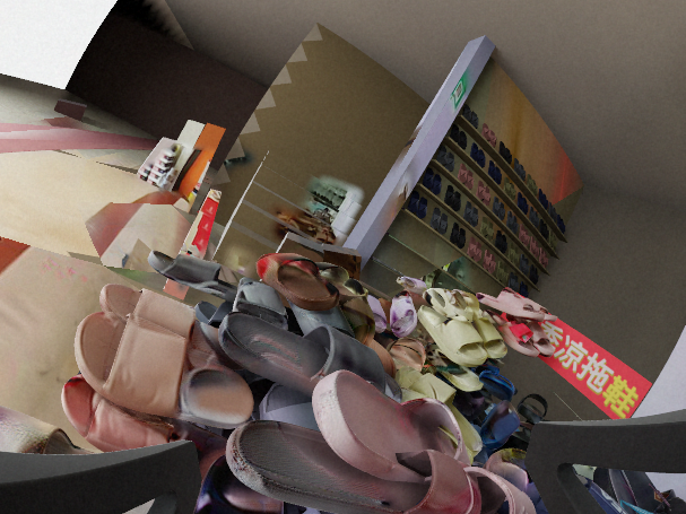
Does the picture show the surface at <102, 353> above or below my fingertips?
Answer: In the picture, the surface at <102, 353> is above the fingertips.
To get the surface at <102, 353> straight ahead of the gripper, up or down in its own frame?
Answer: For pointing at the surface at <102, 353>, the required vertical shift in gripper coordinates is down.
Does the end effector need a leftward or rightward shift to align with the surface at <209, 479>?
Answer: Left!
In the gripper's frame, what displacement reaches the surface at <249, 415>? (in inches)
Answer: Shift 4.2 inches to the left, 5.3 inches down and 11.2 inches forward.
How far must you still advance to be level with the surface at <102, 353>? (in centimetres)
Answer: Approx. 19.6 centimetres.
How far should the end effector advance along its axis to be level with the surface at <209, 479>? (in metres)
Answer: That'd be 0.192 metres.
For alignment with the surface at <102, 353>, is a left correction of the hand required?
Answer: Yes
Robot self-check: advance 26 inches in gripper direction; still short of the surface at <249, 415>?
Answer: No
